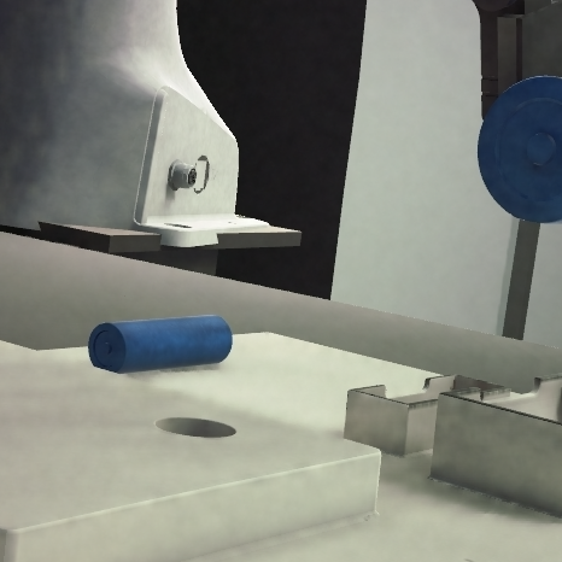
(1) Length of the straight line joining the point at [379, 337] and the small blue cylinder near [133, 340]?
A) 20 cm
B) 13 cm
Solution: A) 20 cm
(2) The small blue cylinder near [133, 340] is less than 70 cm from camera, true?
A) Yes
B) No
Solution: A) Yes
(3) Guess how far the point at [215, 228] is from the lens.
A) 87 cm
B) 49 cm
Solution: A) 87 cm
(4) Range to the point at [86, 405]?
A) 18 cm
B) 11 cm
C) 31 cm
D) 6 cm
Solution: C) 31 cm
